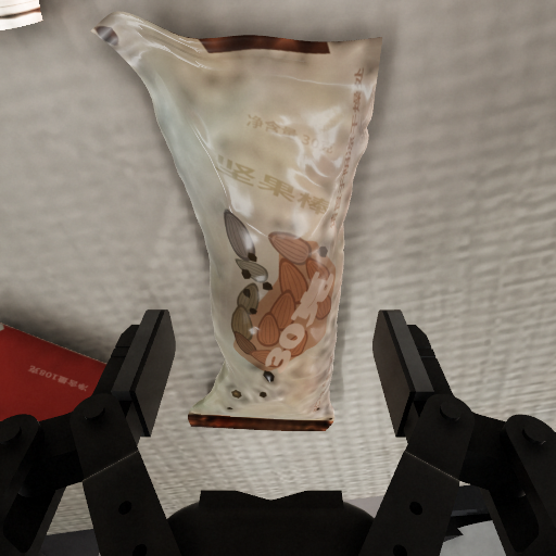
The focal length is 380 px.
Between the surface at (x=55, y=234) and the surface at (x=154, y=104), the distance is 8.1 cm.
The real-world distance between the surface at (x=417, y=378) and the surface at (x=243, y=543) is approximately 6.2 cm.
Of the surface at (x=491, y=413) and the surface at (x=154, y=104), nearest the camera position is the surface at (x=154, y=104).
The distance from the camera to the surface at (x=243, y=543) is 7.5 cm.
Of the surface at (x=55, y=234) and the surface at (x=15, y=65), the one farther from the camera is the surface at (x=55, y=234).
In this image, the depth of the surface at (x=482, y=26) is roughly 11.9 cm.
